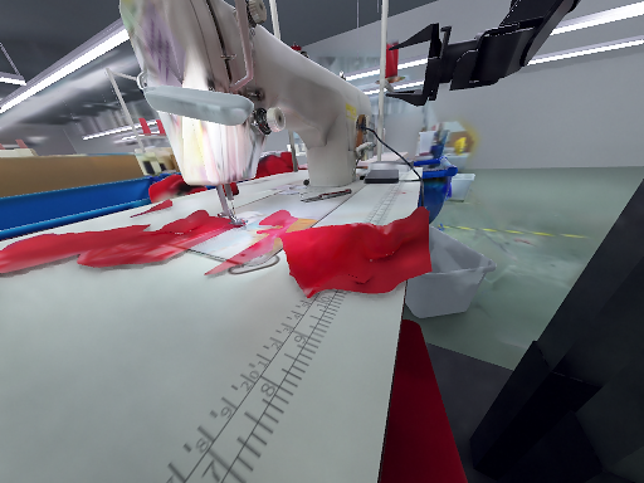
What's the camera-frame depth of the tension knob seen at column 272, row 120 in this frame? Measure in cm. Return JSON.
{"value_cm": 19.4}
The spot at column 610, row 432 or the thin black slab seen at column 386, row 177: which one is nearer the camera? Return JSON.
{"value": "spot at column 610, row 432"}
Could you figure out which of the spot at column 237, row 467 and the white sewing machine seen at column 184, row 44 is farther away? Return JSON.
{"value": "white sewing machine seen at column 184, row 44"}
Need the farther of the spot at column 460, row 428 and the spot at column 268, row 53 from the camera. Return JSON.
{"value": "spot at column 460, row 428"}
